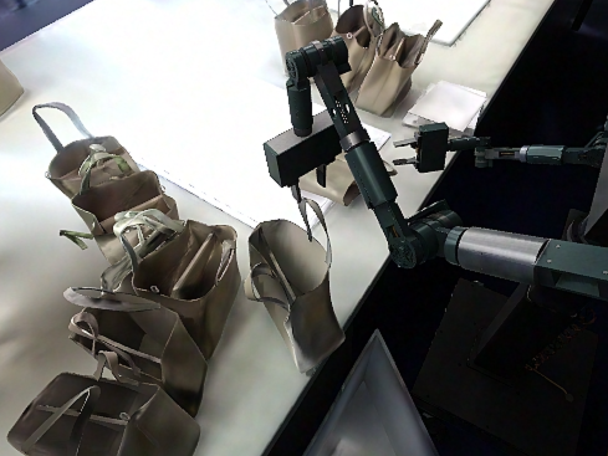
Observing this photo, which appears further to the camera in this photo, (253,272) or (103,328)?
(103,328)

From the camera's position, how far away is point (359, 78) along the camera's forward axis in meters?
1.70

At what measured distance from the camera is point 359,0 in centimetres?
217.2

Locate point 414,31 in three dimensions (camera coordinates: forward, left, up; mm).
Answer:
(1962, -526, 928)

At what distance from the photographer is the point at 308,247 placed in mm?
1041

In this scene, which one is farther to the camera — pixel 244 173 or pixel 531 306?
pixel 244 173

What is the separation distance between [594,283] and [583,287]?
1.3cm

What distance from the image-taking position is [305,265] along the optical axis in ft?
3.54

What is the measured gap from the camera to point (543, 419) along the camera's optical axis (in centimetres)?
135.7

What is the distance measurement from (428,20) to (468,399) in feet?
5.67

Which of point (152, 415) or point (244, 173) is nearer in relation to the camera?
point (152, 415)

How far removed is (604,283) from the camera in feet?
1.48

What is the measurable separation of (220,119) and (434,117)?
0.83 meters

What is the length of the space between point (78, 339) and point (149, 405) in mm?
244

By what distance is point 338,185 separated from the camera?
1298mm

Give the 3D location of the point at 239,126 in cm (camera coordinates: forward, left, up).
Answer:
(164.4, 25.0, 39.7)

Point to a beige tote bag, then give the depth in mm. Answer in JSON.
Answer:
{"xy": [307, 326], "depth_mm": 961}

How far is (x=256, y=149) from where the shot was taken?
5.104 feet
